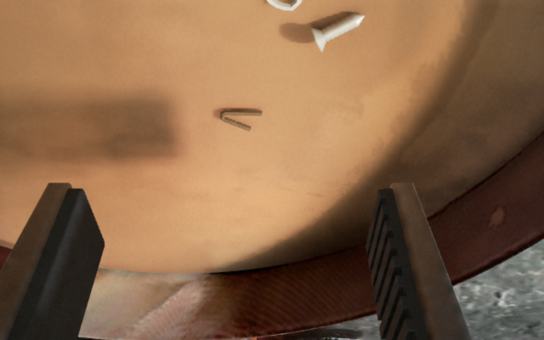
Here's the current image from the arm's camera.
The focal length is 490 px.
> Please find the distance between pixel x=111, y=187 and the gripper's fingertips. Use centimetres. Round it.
6 cm
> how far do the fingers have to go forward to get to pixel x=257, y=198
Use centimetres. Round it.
3 cm
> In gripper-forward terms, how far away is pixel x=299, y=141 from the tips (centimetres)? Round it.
3 cm
